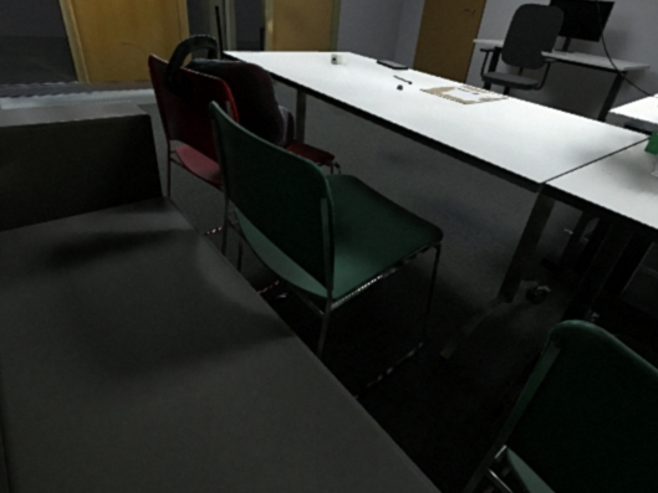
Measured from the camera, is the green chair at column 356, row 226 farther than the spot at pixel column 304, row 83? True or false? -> false
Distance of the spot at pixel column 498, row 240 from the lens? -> Its depth is about 197.2 cm.
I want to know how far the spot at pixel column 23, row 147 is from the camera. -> Depth: 99.4 cm.
